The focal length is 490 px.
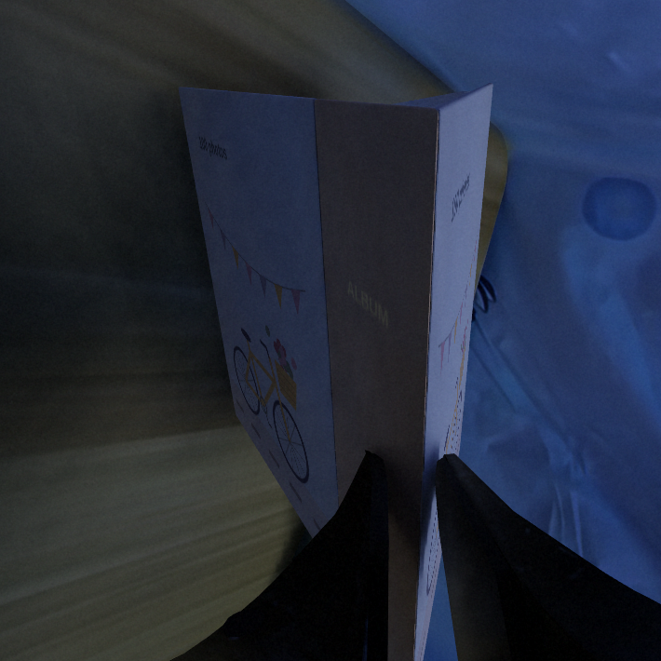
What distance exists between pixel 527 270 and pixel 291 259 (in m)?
0.400

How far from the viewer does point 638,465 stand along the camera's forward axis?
1.383 feet

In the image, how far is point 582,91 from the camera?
0.916ft

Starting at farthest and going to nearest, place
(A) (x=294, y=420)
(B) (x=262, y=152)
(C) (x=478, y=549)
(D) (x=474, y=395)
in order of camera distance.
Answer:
1. (D) (x=474, y=395)
2. (A) (x=294, y=420)
3. (B) (x=262, y=152)
4. (C) (x=478, y=549)

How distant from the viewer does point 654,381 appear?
1.331 feet

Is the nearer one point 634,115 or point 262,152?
point 262,152

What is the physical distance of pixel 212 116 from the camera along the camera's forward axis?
0.183 m

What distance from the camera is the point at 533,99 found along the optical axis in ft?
1.084

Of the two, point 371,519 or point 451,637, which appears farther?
point 451,637

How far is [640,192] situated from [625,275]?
0.234ft

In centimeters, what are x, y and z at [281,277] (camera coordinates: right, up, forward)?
(-1.6, 1.7, 16.3)

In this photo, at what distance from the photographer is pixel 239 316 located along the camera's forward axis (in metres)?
0.226

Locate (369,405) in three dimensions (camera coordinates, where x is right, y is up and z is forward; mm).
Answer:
(10, -19, 122)

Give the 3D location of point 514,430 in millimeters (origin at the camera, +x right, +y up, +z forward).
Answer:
(198, -108, 513)

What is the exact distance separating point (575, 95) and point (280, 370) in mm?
251

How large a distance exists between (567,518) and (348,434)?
0.433 metres

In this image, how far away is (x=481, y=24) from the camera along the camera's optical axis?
250 millimetres

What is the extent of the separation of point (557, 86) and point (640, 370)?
26.2cm

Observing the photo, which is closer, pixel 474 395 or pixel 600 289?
pixel 600 289

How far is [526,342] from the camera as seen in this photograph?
500 millimetres

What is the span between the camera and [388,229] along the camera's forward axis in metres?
0.092

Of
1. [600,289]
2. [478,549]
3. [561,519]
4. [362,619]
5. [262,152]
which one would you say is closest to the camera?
[362,619]

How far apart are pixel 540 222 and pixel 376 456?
0.429 metres
